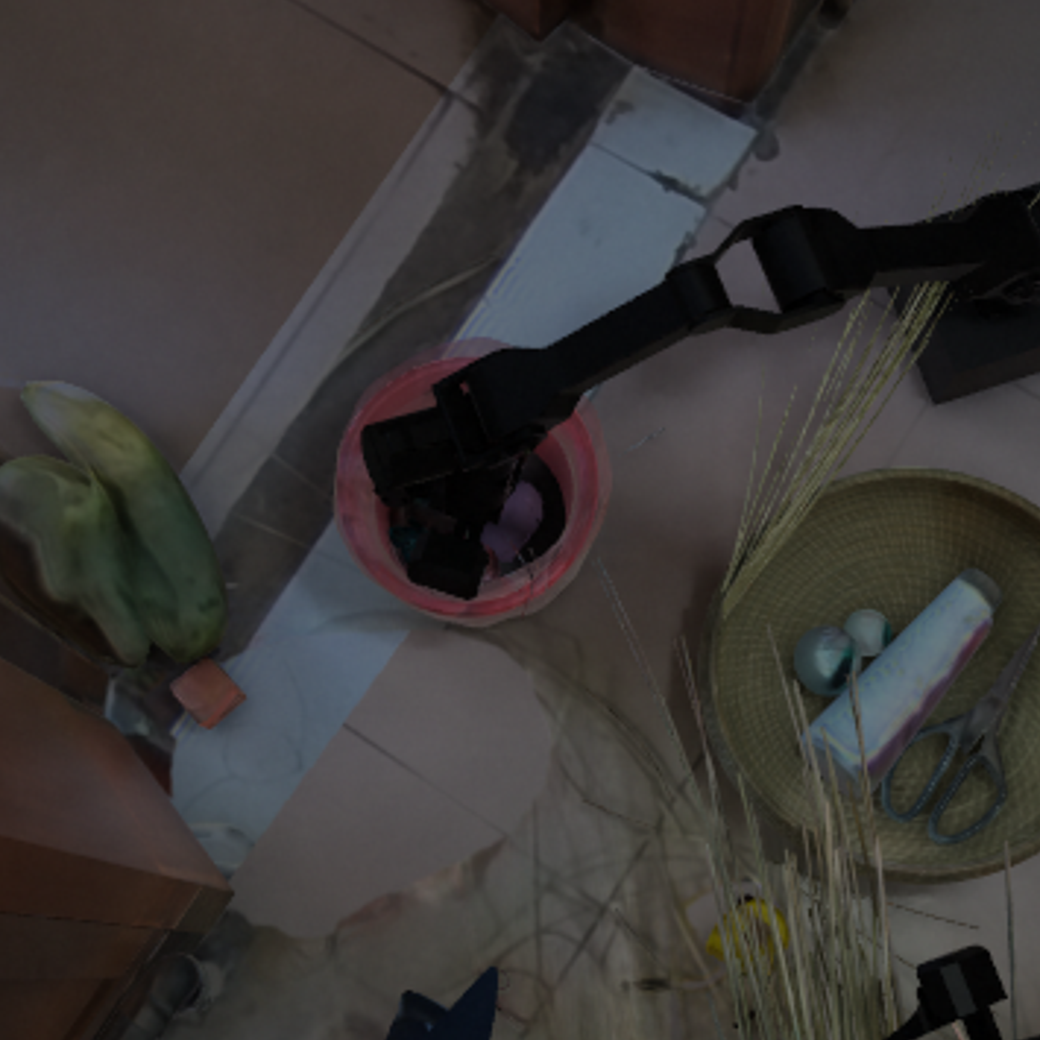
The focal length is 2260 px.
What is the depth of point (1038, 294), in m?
1.858
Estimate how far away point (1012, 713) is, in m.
1.965
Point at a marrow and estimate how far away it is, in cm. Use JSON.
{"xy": [74, 546], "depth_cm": 205.8}
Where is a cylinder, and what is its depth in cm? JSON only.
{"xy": [977, 596], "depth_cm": 195.2}
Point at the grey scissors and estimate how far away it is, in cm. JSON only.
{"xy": [994, 701], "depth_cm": 194.8}
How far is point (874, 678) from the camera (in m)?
1.937
